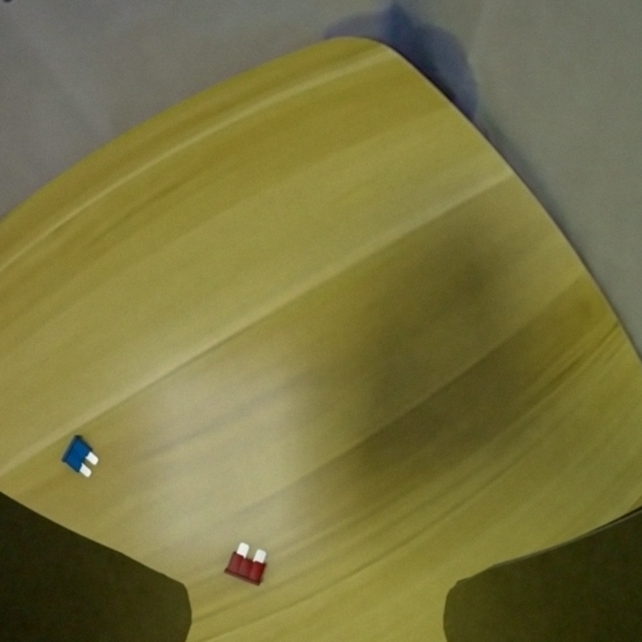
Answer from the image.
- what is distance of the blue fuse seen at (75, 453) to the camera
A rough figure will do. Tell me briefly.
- It's 19 cm away.
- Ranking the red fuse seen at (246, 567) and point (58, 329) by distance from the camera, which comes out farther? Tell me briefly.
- Point (58, 329) is further away.
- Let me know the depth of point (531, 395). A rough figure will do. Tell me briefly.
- It's 20 cm away.
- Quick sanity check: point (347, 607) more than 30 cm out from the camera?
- nope
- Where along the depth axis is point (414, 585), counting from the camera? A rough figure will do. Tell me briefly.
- About 17 cm from the camera.
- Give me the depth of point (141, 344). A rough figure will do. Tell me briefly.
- About 21 cm from the camera.
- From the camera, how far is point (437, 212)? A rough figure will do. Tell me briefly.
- 23 cm.
